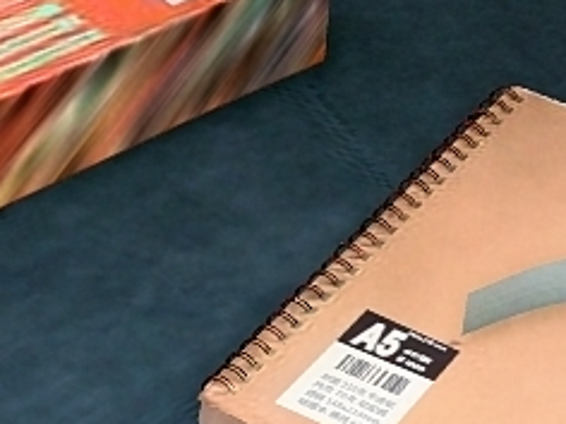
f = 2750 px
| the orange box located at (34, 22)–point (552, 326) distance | 21.8cm. |
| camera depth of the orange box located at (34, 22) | 98.4cm. |
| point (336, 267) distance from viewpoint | 94.2cm. |
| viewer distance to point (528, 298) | 92.2cm. |
